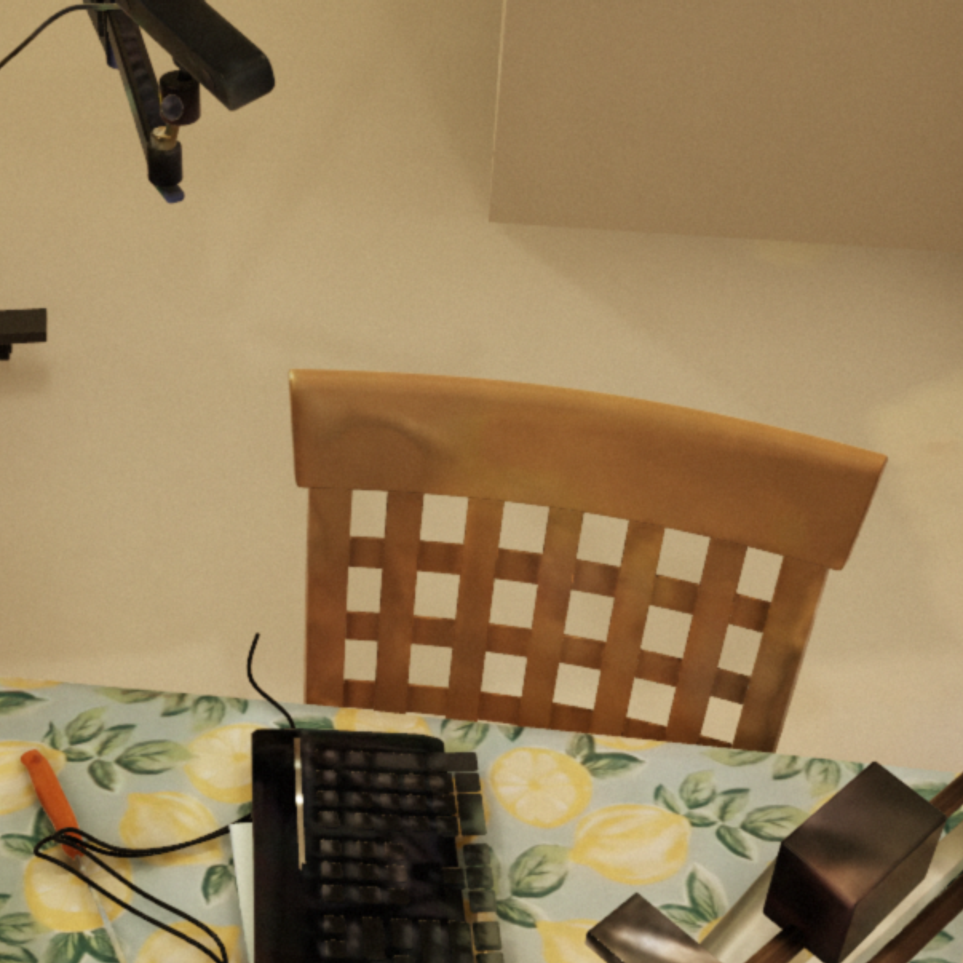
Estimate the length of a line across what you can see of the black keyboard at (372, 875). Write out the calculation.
Real size ≈ 14.0 cm
Edge pixels: (252, 875), (464, 875)
Apparent size = 464 - 252 = 212 px
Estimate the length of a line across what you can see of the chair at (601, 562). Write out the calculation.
Real size ≈ 38.1 cm
Edge pixels: (306, 531), (825, 586)
Apparent size = √((825 - 306)² + (586 - 531)²) = 522 px
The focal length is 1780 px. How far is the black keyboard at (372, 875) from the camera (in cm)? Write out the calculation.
Distance = focal length · real size / apparent size = 1780 · 14.0 / 212 = 117.5 cm
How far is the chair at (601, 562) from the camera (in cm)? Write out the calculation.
Distance = focal length · real size / apparent size = 1780 · 38.1 / 522 = 129.9 cm
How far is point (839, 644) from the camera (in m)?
2.45
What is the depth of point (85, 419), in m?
2.82
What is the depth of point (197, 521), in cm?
263.3
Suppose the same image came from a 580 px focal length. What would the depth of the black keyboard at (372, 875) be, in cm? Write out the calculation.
Distance = focal length · real size / apparent size = 580 · 14.0 / 212 = 38.3 cm
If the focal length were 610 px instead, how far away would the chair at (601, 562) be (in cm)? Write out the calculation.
Distance = focal length · real size / apparent size = 610 · 38.1 / 522 = 44.5 cm
